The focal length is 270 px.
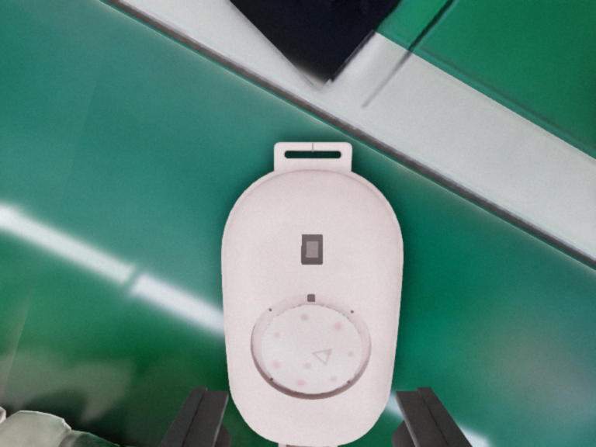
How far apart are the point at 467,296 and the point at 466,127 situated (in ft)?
0.312

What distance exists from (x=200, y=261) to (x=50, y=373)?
0.137 m

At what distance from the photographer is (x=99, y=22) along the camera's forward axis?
131 millimetres

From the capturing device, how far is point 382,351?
13.5 cm

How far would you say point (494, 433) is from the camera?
0.178 m

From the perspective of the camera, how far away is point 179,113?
5.50 inches

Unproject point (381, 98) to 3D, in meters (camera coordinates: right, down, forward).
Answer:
(0.041, -0.061, 0.131)

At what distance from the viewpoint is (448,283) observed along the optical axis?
0.511 ft

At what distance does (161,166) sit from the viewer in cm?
14.6

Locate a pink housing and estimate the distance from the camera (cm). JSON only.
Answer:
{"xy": [336, 230], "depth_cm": 12.3}

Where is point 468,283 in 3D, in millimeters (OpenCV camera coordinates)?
(99, 35, 155)

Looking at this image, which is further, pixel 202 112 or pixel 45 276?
pixel 45 276

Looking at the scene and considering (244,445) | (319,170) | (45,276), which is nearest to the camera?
(319,170)

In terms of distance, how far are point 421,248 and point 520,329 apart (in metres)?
0.081

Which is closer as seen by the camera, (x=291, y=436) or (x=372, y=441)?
(x=291, y=436)

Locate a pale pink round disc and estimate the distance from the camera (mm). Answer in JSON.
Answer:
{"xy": [298, 340], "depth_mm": 129}

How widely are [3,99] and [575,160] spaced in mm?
297

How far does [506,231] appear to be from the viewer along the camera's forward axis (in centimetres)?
14.7

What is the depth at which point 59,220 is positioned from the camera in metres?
0.156
